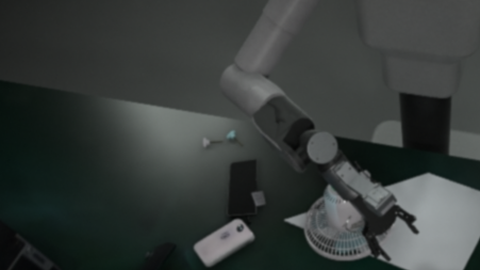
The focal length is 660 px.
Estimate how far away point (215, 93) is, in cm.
279.6
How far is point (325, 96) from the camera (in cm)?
269.5
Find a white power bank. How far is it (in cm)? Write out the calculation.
Position in the image: (232, 240)
Endpoints: (200, 257), (247, 228)
Size in the image = sqrt((247 - 200)^2 + (257 - 228)^2) = 55 px
Physical size ≈ 13.4 cm
Distance = focal length * physical size / size in the image = 660 * 13.4 / 55 = 160.8 cm
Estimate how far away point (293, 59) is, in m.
2.813
